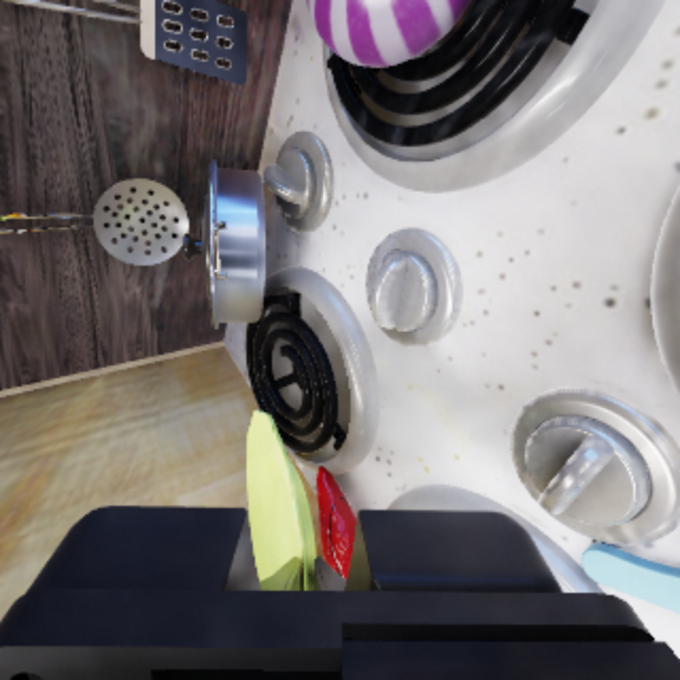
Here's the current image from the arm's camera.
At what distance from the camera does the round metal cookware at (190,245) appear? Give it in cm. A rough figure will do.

24cm.

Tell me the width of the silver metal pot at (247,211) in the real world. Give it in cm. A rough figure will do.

3cm.

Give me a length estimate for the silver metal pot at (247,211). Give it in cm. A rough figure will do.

8cm.

